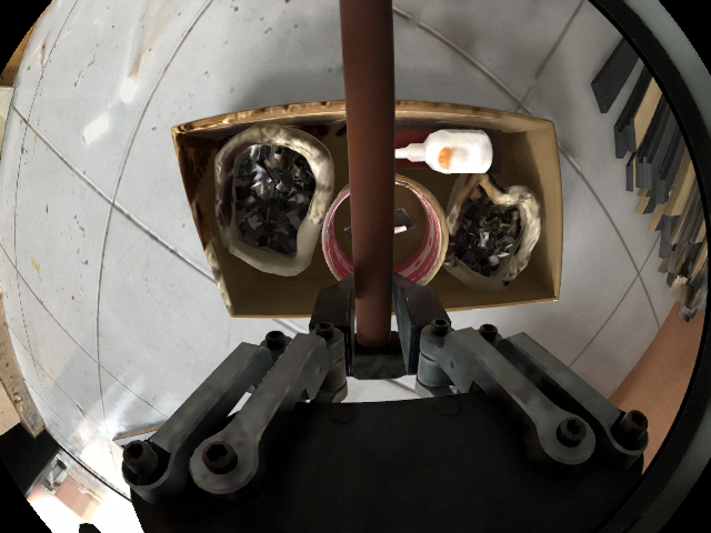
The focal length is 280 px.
| the frame moulding seen at x=636, y=127 depth estimate | 15.8 cm |
| depth at the surface at x=413, y=335 | 8.0 cm |
| the surface at x=450, y=148 compared to the surface at x=302, y=248, nearer | The surface at x=450, y=148 |
| distance from camera to the surface at x=444, y=288 | 21.2 cm |
